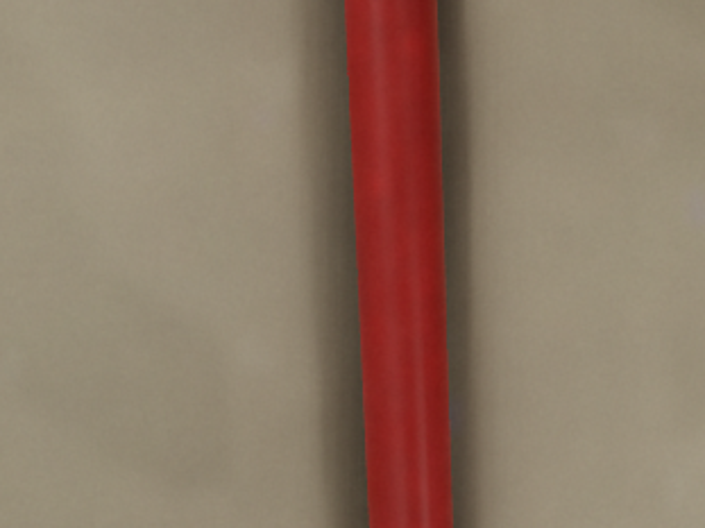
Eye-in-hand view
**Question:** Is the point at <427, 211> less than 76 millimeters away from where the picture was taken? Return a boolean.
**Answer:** False

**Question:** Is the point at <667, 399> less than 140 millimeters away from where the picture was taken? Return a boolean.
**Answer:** False

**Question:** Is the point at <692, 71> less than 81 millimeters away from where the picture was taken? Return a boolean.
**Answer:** False

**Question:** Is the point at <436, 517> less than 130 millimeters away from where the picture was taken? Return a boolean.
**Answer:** False

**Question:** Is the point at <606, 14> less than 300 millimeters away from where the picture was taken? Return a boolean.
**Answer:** True

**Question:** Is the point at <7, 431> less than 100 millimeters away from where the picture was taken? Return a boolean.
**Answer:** False

